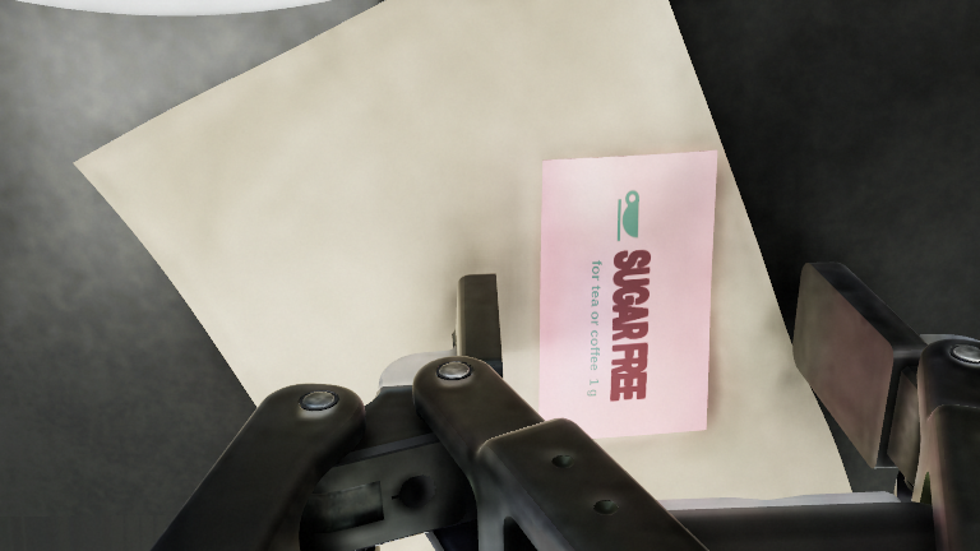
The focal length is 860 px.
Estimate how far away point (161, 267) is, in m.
0.164
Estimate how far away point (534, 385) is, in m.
0.178
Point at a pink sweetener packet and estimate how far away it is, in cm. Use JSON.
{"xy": [604, 253], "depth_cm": 16.4}
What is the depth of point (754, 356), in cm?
17.4
